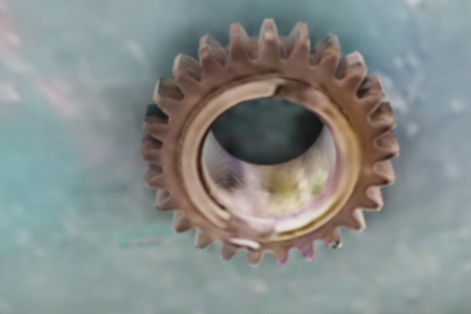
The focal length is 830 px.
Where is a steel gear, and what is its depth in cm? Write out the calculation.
Position in the image: (247, 67)
Edge pixels: (142, 142), (397, 142)
Size in pixels = 397 − 142 = 255 px
Physical size ≈ 7.6 cm
Depth = focal length × physical size / size in pixels = 830 × 7.6 / 255 = 24.7 cm
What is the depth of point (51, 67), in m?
0.267
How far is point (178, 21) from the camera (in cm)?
25.8
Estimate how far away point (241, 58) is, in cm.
22.6
